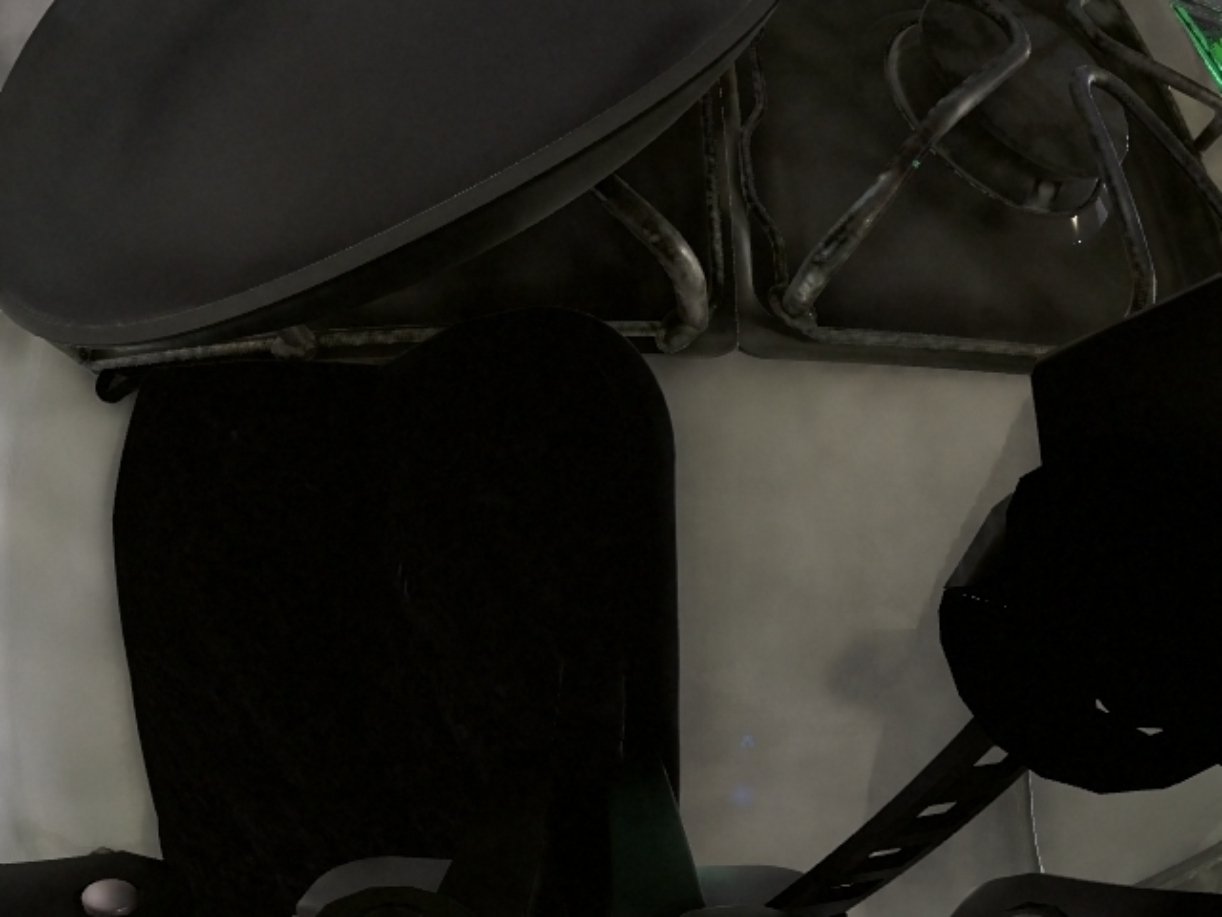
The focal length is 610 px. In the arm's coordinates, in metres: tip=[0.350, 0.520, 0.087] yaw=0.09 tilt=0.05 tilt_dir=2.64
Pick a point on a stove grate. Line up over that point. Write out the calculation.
Stove grate: at (806, 283)
Spot straight below the gripper: (613, 705)
Error right in the picture ≈ 0.043 m
Error up in the picture ≈ 0.091 m
Picture right, in the arm's axes = (cos(yaw), sin(yaw)) = (cos(0.09), sin(0.09)) = (0.996, 0.090)
Picture up, in the arm's axes = (-sin(yaw), cos(yaw)) = (-0.090, 0.996)
Move = error right * picture right + error up * picture up = 0.043 * (0.996, 0.090) + 0.091 * (-0.090, 0.996) = (0.035, 0.095) m
Goal = tip + move = (0.350, 0.520) + (0.035, 0.095) = (0.385, 0.615) m
Length of the move = sqrt(0.035^2 + 0.095^2) = 0.101 m
Lined up to begin with (within 0.02 m)? 0.101 >= 0.02, so no
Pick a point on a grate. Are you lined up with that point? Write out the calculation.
Grate: at (690, 312)
Spot straight below the gripper: (613, 705)
Error right in the picture ≈ 0.018 m
Error up in the picture ≈ 0.088 m
Picture right, in the arm's axes = (cos(yaw), sin(yaw)) = (cos(0.09), sin(0.09)) = (0.996, 0.090)
Picture up, in the arm's axes = (-sin(yaw), cos(yaw)) = (-0.090, 0.996)
Move = error right * picture right + error up * picture up = 0.018 * (0.996, 0.090) + 0.088 * (-0.090, 0.996) = (0.010, 0.089) m
Goal = tip + move = (0.350, 0.520) + (0.010, 0.089) = (0.360, 0.609) m
Length of the move = sqrt(0.010^2 + 0.089^2) = 0.090 m
Lined up (within 0.02 m)? 0.090 >= 0.02, so no
